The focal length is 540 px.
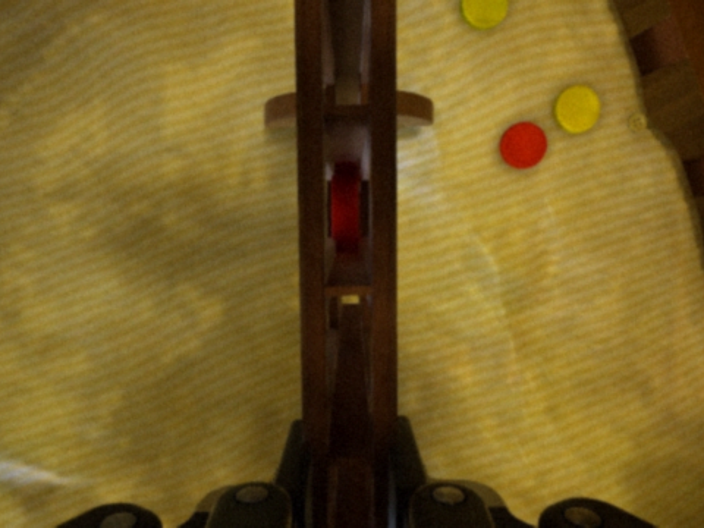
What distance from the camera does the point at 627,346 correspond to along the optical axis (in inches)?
15.53

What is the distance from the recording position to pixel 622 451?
1.297ft

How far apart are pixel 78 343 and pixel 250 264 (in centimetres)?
13.7

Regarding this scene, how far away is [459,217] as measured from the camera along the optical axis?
38.4 centimetres

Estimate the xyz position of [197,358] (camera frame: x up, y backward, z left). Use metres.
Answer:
(-0.070, -0.398, 0.115)

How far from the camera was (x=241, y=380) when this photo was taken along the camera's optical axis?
15.81 inches

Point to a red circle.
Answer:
(525, 145)

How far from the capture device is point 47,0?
36.2 cm

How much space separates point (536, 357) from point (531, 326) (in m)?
0.02

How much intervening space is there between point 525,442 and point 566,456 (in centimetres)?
3.2

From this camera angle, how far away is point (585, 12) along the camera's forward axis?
374 millimetres

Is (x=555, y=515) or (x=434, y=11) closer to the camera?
(x=555, y=515)

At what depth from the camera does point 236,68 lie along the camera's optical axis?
1.231 ft

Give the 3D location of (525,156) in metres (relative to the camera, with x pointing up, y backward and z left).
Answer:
(0.075, -0.373, -0.121)

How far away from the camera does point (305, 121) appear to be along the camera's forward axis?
0.332 ft

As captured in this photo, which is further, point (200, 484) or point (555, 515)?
point (200, 484)

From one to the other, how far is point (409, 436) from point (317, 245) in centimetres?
4.5

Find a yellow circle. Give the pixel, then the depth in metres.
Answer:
[574, 113], 0.373 metres

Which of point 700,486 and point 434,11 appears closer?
point 434,11
